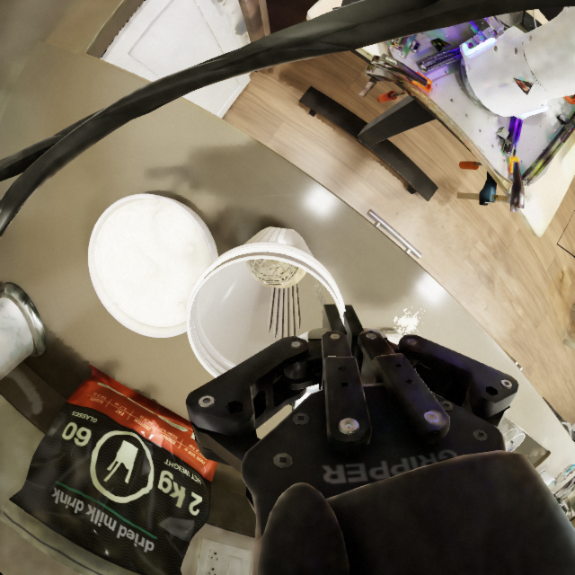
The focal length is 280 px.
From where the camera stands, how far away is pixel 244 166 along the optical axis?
1.000 feet

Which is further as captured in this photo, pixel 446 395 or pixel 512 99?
pixel 512 99

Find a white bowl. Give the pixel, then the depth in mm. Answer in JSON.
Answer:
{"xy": [174, 331], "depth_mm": 305}

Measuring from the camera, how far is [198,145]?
0.294m

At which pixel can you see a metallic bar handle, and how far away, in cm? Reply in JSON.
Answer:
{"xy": [411, 249], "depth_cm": 45.5}

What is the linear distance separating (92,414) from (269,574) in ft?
1.476

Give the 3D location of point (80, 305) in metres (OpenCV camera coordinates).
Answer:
(-0.338, 0.030, 0.370)

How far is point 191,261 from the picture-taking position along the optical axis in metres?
0.288

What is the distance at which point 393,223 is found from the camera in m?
1.235

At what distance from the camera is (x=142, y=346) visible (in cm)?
39.2

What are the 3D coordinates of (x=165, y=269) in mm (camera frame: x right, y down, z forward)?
(-140, -20, 301)

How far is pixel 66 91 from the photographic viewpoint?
0.250m

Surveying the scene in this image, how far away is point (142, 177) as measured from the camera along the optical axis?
0.306 meters

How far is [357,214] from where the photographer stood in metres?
0.324

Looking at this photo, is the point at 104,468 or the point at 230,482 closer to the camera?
the point at 104,468

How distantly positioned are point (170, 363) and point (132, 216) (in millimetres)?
238

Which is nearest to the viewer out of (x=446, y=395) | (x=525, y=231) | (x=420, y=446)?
(x=420, y=446)

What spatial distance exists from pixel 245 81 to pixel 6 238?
96.0 centimetres

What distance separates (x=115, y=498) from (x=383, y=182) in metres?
1.369
